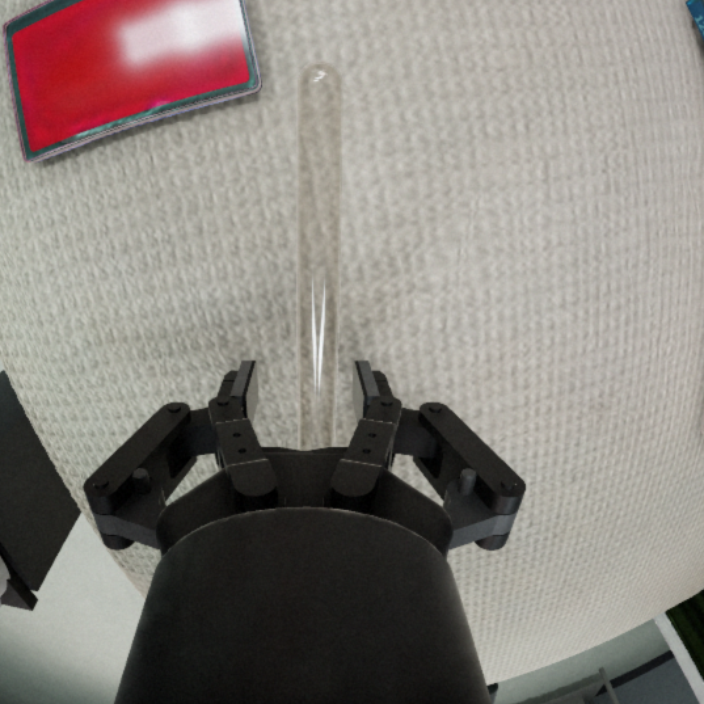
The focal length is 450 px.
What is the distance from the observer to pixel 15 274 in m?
0.19

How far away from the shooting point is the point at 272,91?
17.2 centimetres

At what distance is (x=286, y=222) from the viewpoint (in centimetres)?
19.8

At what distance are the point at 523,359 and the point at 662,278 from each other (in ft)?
0.35

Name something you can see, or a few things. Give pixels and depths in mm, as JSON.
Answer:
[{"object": "transparent glass cylinder", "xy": [317, 293], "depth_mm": 192}]

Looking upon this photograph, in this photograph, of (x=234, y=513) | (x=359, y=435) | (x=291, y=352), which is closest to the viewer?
(x=234, y=513)

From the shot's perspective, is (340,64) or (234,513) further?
(340,64)

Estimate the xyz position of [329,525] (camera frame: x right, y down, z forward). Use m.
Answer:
(-0.004, 0.033, 0.081)

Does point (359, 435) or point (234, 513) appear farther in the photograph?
point (359, 435)

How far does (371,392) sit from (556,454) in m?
0.17

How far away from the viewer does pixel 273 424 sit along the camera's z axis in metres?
0.24

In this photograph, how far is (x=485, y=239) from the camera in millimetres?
209

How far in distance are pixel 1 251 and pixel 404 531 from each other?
243 mm

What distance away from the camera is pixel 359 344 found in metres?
0.23

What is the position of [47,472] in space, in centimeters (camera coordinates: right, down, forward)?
(-31.0, 13.5, 37.9)

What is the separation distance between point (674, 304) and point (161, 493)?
0.974ft

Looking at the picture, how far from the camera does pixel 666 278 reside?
22.8 centimetres

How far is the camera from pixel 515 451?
10.49 inches
